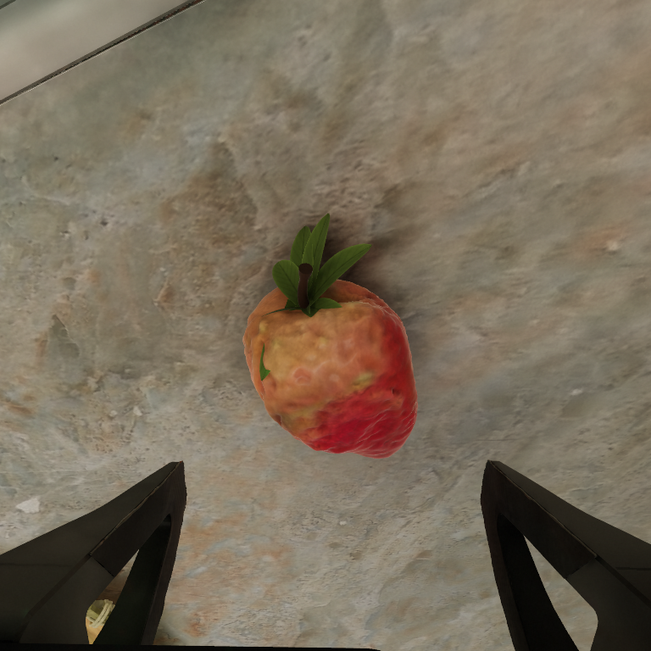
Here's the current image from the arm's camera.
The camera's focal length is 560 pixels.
| point column 275, row 280 left-right relation to gripper | left |
| point column 258, row 464 left or right of hand | left |
| required lateral move for point column 173, row 623 | left |
| Wrist camera up/down from the tool axis toward point column 275, row 280 | up |
| point column 173, row 623 up/down from approach axis (gripper frame) | down 6.7 inches |
